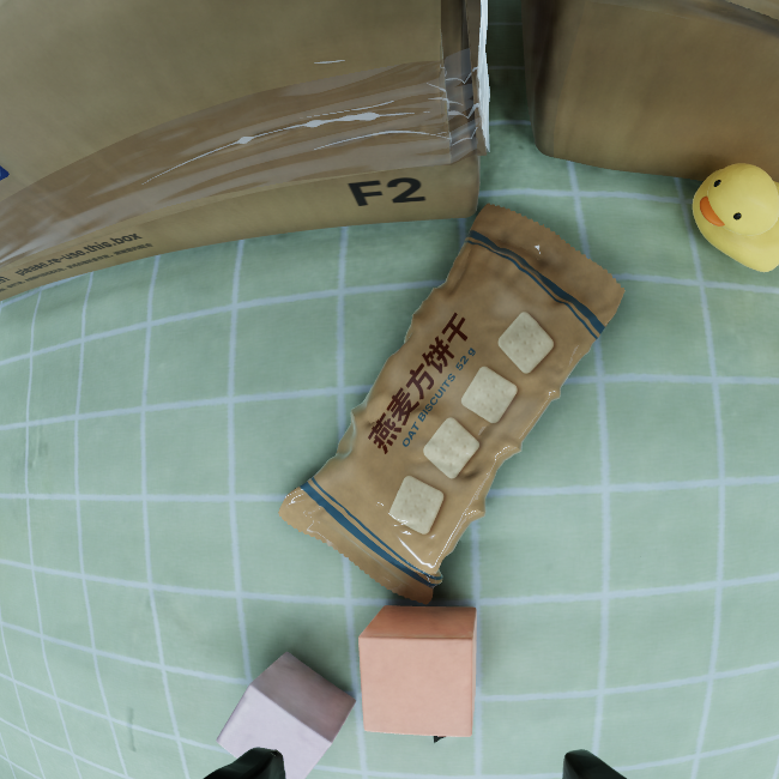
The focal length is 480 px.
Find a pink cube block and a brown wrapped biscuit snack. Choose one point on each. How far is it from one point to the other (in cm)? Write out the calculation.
Pink cube block: pixel (283, 718), depth ~ 13.8 cm
Brown wrapped biscuit snack: pixel (489, 299), depth ~ 15.1 cm
Offset in the image plane ~ 15.6 cm
Depth offset = 15.1 - 13.8 = 1.3 cm
Distance = sqrt(offset in the image plane**2 + depth offset**2) = sqrt(15.6**2 + 1.3**2) = 15.7 cm
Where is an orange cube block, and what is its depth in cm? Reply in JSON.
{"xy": [438, 662], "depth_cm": 13.3}
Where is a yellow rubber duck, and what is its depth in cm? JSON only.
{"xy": [743, 194], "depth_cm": 12.2}
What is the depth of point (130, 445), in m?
0.185
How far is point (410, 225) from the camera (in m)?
0.173
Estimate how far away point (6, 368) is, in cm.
19.7
